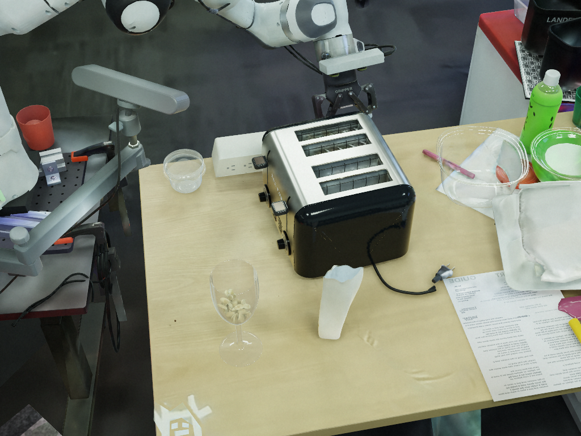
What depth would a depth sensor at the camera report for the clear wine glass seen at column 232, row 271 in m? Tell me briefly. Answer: Roughly 1.30 m.
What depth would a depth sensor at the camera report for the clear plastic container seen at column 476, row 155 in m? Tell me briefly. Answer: Roughly 1.70 m.
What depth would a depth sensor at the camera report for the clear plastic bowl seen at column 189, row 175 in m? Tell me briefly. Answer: Roughly 1.63 m.
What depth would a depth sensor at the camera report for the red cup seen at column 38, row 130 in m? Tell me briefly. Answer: Roughly 1.71 m.
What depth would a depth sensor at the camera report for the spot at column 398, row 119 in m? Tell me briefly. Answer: Roughly 3.06 m.
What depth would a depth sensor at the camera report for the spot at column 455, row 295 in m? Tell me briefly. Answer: Roughly 1.48 m.
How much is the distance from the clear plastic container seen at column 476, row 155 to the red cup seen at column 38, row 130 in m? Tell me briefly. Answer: It comes to 0.99 m.
